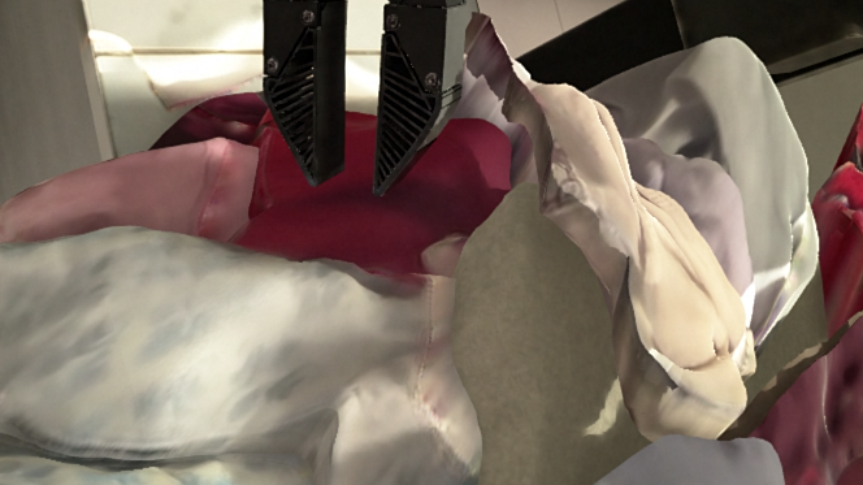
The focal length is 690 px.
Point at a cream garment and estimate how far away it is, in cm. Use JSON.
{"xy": [666, 346], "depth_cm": 22.6}
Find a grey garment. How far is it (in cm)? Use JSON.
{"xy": [682, 102], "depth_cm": 28.3}
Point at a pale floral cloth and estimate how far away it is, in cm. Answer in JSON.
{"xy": [116, 471], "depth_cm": 24.2}
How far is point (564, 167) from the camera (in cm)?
22.9
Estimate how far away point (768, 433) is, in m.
0.24
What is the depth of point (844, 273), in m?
0.36
